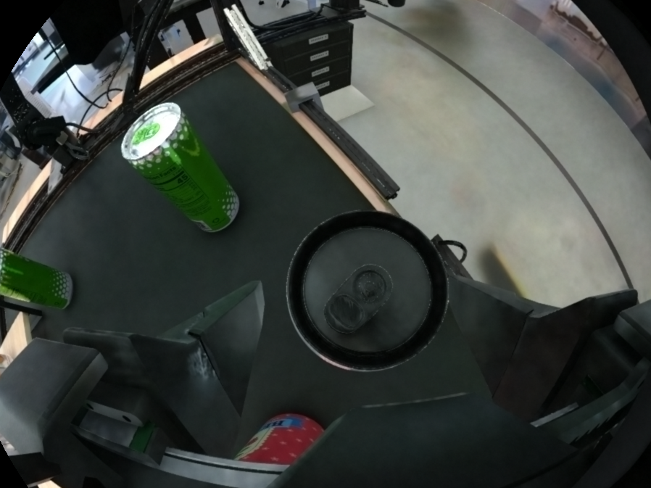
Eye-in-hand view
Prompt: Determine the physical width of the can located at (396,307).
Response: 5.4 centimetres

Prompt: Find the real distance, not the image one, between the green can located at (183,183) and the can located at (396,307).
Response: 17.5 centimetres

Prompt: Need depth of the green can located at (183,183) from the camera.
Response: 16.7 centimetres

